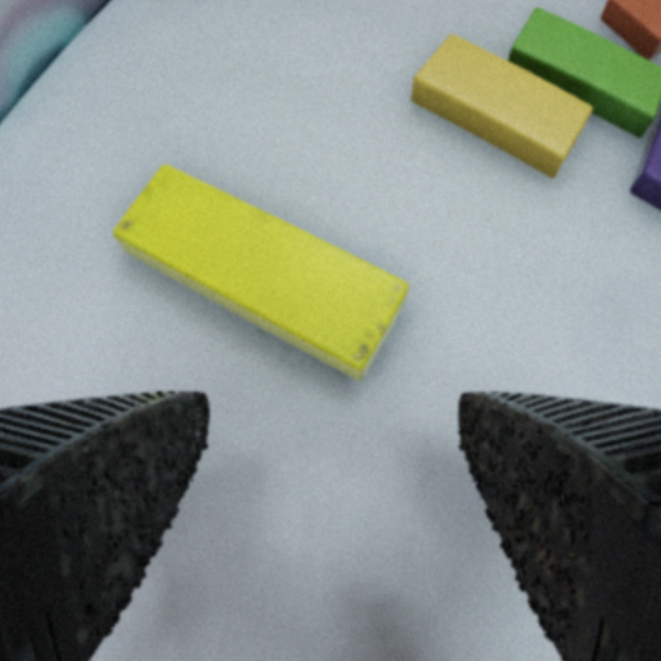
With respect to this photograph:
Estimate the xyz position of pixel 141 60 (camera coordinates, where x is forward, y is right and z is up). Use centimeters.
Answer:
(23.3, -7.9, 11.1)

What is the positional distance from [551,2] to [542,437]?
23.5 centimetres

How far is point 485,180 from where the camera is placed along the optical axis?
0.209 meters

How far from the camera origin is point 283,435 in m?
0.183

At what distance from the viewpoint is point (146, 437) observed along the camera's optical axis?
9.2 cm

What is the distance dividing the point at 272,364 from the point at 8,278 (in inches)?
4.05

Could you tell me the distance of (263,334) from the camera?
7.62 inches

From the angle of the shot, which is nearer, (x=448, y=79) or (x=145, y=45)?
(x=448, y=79)

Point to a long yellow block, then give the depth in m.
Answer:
(191, 231), 0.189 m

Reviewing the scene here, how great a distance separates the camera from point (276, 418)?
185 millimetres

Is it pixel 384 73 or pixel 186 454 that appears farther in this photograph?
pixel 384 73

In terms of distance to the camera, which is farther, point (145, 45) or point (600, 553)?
point (145, 45)

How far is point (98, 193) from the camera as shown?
212mm

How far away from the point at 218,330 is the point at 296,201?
0.170 ft

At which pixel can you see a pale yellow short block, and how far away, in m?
(469,83), 0.205 m

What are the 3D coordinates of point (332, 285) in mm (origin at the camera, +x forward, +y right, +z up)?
(181, 1, 13)

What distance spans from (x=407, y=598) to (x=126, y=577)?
10.7 cm

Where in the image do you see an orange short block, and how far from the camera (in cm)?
(646, 23), 21.4 cm

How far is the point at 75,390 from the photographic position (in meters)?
0.190

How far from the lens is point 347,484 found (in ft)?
0.585
